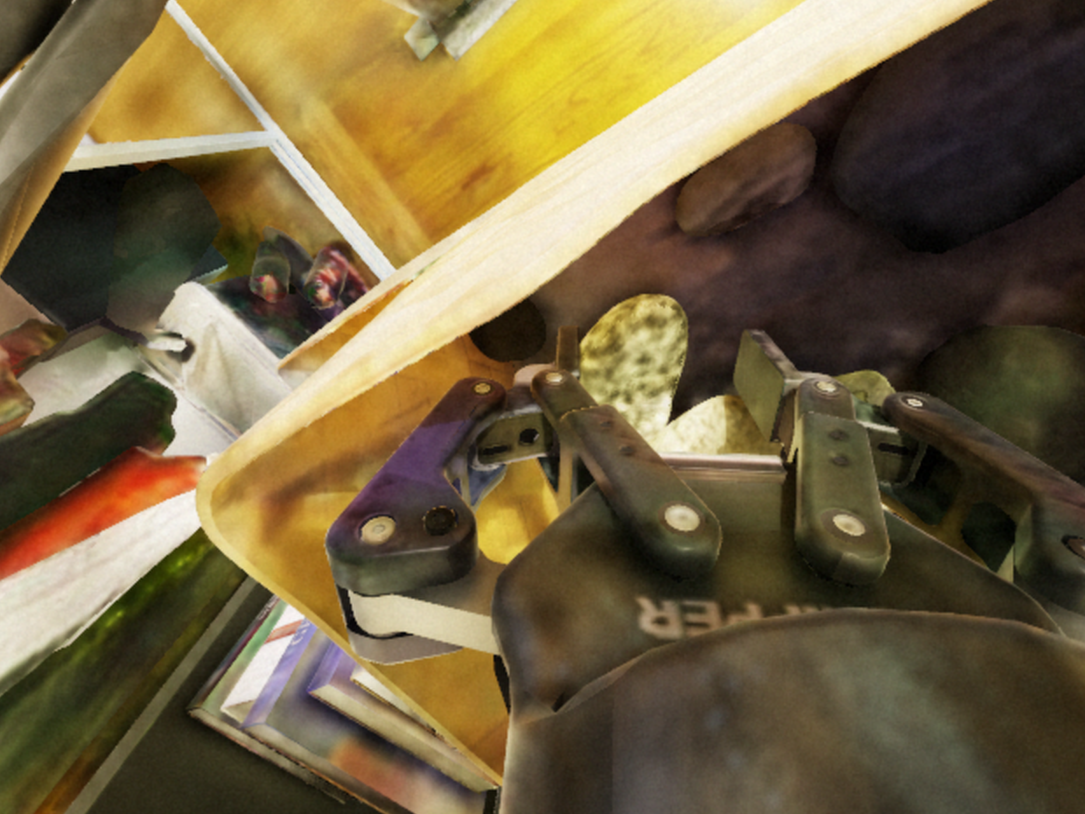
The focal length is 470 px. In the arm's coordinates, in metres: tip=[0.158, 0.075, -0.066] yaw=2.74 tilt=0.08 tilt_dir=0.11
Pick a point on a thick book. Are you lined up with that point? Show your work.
Thick book: pixel (406, 790)
Going straight down, the gripper lands at: (653, 330)
Offset right in the picture ≈ -0.137 m
Offset up in the picture ≈ -0.360 m
Picture right, in the arm's axes = (cos(yaw), sin(yaw)) = (cos(2.74), sin(2.74)) = (-0.920, 0.391)
Picture up, in the arm's axes = (-sin(yaw), cos(yaw)) = (-0.391, -0.920)
Move = offset right × picture right + offset up × picture up = -0.137 × (-0.920, 0.391) + (-0.360) × (-0.391, -0.920) = (0.267, 0.278) m
New position = tip + move = (0.158, 0.075) + (0.267, 0.278) = (0.425, 0.353) m
Length of the move = √(0.267² + 0.278²) = 0.385 m
Lined up (within 0.02 m)? 0.385 ≥ 0.02, so no
